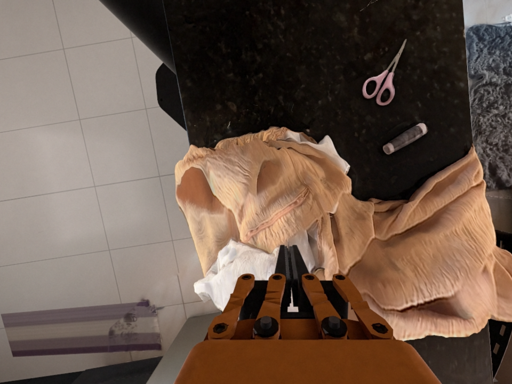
How should I move — left/right, up/down — so the gripper aims at the pink scissors in cm?
Just 12.1 centimeters to the right and 20.2 centimeters up.
I want to know the distance between the gripper fingertips and the grey thread spool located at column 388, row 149. Answer in cm.
The gap is 19.2 centimeters.
How far does the TCP still need to travel forward to reach the level of the pink scissors in cm?
The pink scissors: 8.9 centimeters.
